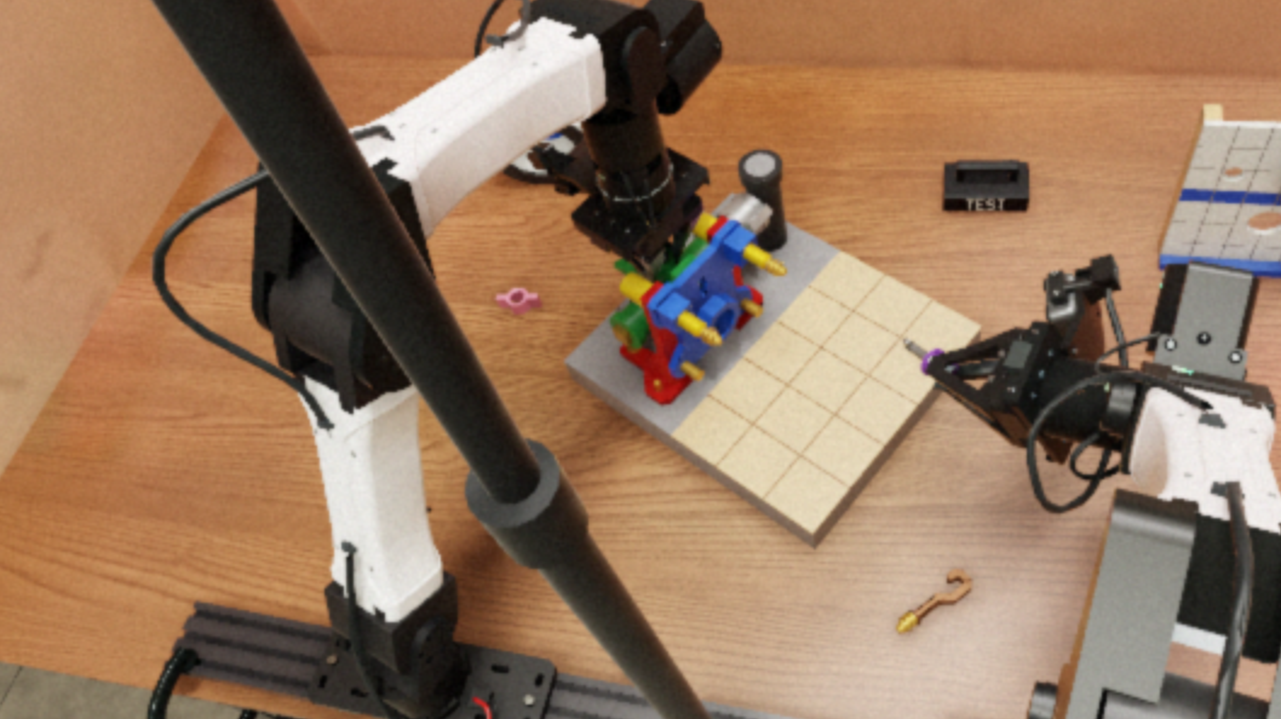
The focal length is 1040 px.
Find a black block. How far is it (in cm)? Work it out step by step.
Position in the image: (984, 194)
Edges: (941, 186), (1028, 186)
Span in the image = 1028 − 941 = 87 px
Actual span ≈ 8.5 cm
Distance = focal length × actual span ÷ span in the image = 1040 × 8.5 ÷ 87 = 101.6 cm
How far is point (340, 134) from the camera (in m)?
0.227
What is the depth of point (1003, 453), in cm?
91.2
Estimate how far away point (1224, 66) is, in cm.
110.1
